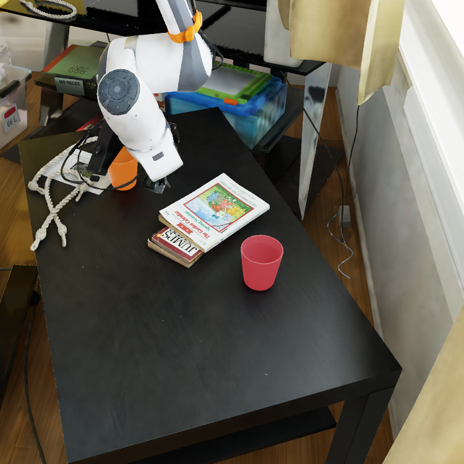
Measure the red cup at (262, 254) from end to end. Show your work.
Actual size ≈ 10.3 cm
Edge pixels: (262, 235), (262, 290)
Size in the image = 290 − 235 = 55 px
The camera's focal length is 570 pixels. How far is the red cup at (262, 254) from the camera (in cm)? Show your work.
Distance from the camera = focal length × actual size ÷ size in the image = 570 × 10.3 ÷ 55 = 106.7 cm
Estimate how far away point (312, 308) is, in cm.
102.9
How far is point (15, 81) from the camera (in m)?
2.187
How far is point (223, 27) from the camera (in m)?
1.759
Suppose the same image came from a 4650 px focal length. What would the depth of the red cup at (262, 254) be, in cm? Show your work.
Distance from the camera = focal length × actual size ÷ size in the image = 4650 × 10.3 ÷ 55 = 870.8 cm
